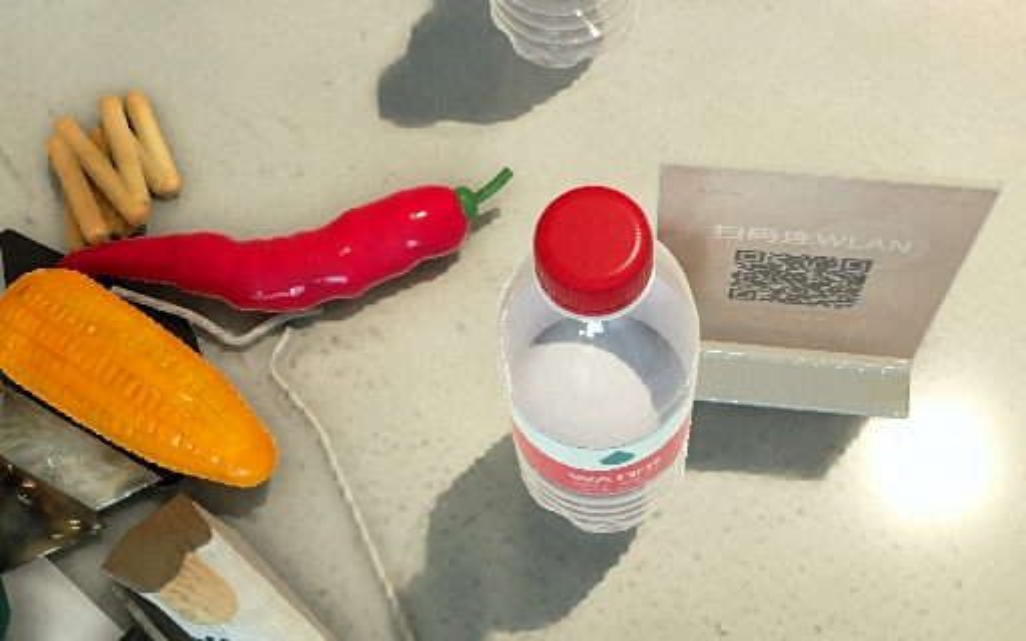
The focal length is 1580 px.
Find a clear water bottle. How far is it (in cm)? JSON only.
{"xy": [586, 383], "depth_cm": 44.0}
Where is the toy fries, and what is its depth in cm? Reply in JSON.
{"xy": [89, 171], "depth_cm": 63.7}
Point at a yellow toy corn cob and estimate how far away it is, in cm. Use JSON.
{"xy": [71, 343], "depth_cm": 57.5}
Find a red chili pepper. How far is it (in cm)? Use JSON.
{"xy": [267, 265], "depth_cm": 60.3}
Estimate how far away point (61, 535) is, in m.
0.59
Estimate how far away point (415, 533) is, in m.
0.59
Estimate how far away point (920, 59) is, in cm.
64.9
